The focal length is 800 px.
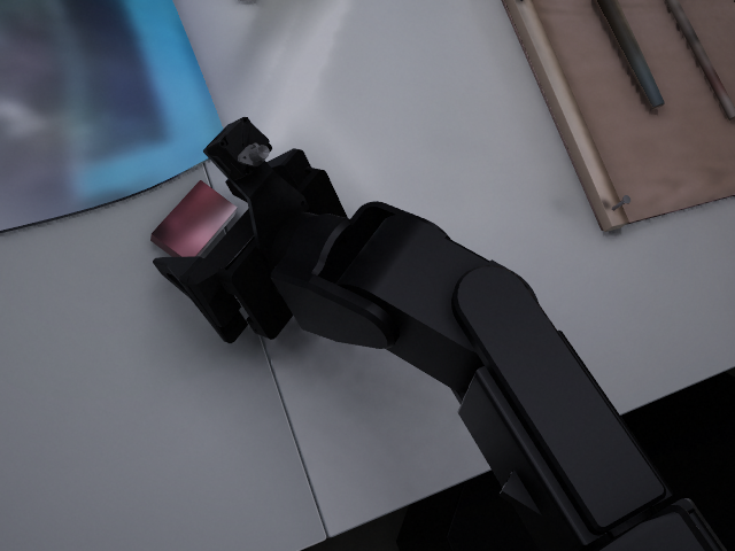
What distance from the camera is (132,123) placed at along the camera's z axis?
61.0 centimetres

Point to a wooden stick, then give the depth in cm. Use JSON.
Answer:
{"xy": [705, 67], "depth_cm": 80.5}

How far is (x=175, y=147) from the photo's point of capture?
2.020ft

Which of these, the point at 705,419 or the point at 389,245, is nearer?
the point at 389,245

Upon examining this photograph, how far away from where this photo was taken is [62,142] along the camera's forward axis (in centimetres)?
58.7

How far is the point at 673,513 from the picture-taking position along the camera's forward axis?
1.149 ft

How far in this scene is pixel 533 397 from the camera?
0.407 m

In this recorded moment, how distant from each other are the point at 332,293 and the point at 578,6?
0.490m

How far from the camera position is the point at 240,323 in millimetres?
542

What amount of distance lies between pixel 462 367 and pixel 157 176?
11.38 inches

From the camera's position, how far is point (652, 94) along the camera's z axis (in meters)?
0.761

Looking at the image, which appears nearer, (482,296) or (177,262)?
(482,296)

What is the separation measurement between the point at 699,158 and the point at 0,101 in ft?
2.017

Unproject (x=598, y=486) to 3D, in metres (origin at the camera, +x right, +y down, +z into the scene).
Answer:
(0.111, 0.101, 0.387)

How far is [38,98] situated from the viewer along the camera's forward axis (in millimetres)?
591

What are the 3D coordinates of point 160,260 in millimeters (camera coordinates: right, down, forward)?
(-142, -11, 551)

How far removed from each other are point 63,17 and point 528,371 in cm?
44.8

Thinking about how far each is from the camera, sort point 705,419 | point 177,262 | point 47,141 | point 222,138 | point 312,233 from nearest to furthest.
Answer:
point 222,138 → point 312,233 → point 177,262 → point 47,141 → point 705,419

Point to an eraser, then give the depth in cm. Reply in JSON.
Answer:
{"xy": [215, 210], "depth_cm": 59.8}
